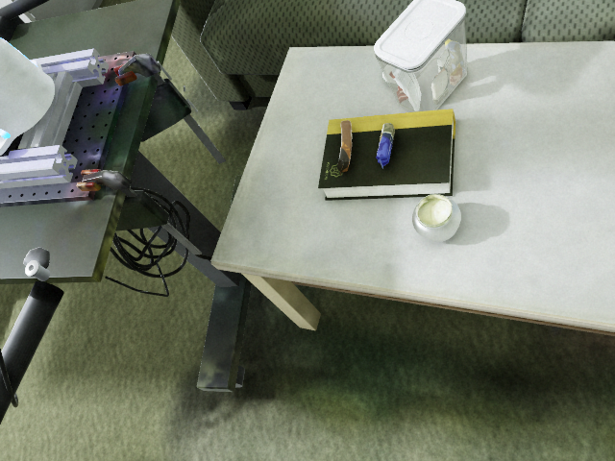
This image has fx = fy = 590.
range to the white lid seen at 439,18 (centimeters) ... 105.6
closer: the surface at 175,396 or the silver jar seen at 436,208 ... silver jar seen at 436,208
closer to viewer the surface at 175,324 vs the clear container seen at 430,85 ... clear container seen at 430,85
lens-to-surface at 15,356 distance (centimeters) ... 59.6
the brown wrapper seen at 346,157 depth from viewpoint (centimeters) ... 108.9
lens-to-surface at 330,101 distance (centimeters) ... 126.6
